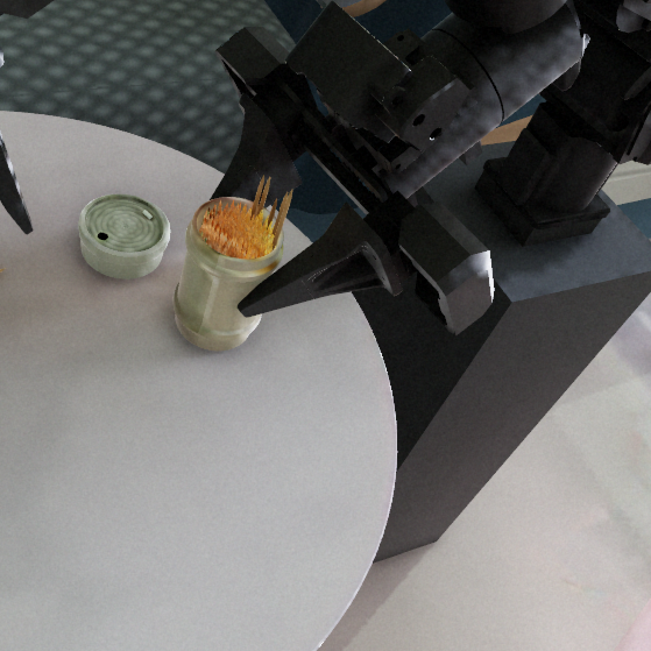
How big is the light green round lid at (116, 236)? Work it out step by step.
True size ≈ 4.9 cm
Opposite edges: (80, 236), (169, 236)
Size in pixels = 169 - 80 = 89 px
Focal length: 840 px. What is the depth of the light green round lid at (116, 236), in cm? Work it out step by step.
Depth = focal length * true size / size in pixels = 840 * 4.9 / 89 = 46.2 cm
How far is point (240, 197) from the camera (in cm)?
43.4
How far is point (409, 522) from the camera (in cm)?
79.9
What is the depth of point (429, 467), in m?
0.699
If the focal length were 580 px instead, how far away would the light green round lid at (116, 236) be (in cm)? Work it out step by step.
Depth = focal length * true size / size in pixels = 580 * 4.9 / 89 = 31.9 cm
